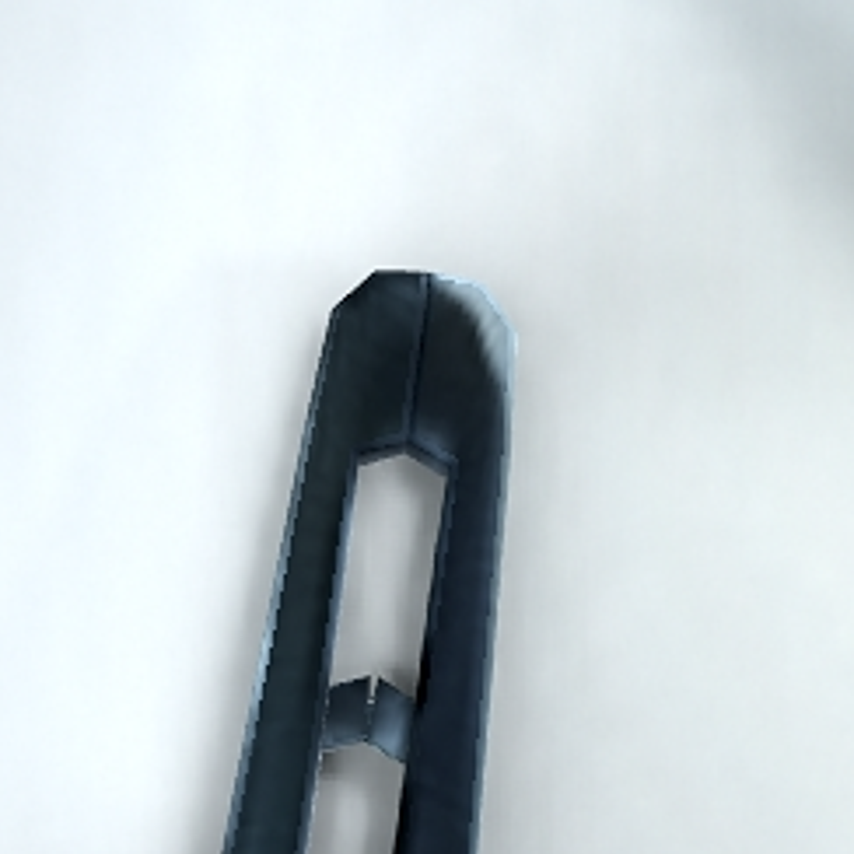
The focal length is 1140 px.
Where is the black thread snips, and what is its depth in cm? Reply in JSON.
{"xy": [425, 390], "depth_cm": 11.9}
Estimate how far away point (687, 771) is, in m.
0.111
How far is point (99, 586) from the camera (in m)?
0.119
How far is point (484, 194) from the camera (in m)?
0.133
